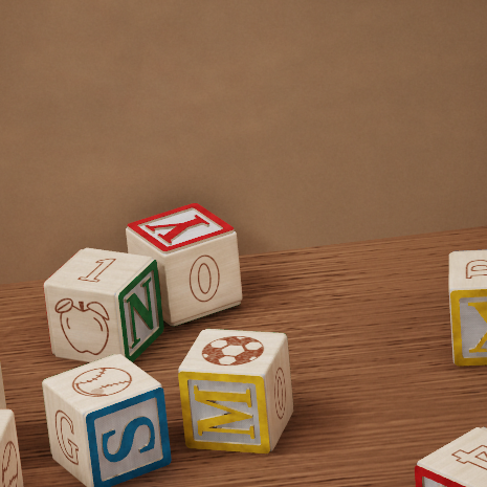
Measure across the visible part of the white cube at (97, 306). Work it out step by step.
Real span ≈ 4.1 cm
Edge pixels: (46, 312), (161, 299)
Apparent span = √((161 − 46)² + (312 − 299)²) = 116 px
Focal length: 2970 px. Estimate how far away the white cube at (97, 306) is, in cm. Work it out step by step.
Depth = focal length × real span / apparent span = 2970 × 4.1 / 116 = 105.0 cm
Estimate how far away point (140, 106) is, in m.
1.067
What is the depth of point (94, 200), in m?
1.082
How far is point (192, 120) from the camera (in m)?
1.071
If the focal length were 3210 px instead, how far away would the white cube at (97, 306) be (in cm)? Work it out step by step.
Depth = focal length × real span / apparent span = 3210 × 4.1 / 116 = 113.5 cm
